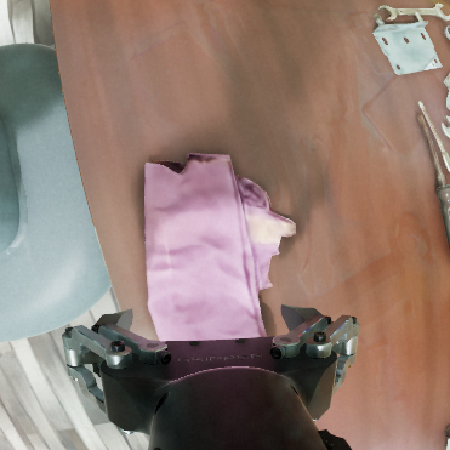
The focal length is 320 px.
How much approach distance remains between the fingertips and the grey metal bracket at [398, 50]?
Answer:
The grey metal bracket at [398, 50] is 29 mm ahead.
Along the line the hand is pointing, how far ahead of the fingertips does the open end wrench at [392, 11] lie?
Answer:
Approximately 25 mm.
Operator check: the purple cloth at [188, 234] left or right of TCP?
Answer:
My answer: left.
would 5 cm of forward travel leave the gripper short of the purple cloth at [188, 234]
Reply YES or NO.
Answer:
NO
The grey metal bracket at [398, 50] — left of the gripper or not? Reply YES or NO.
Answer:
NO
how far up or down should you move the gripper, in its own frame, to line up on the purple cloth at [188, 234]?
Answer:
In the gripper's frame, the vertical correction needed to align with the purple cloth at [188, 234] is 51 mm up.
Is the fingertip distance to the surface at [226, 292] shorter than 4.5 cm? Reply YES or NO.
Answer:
YES
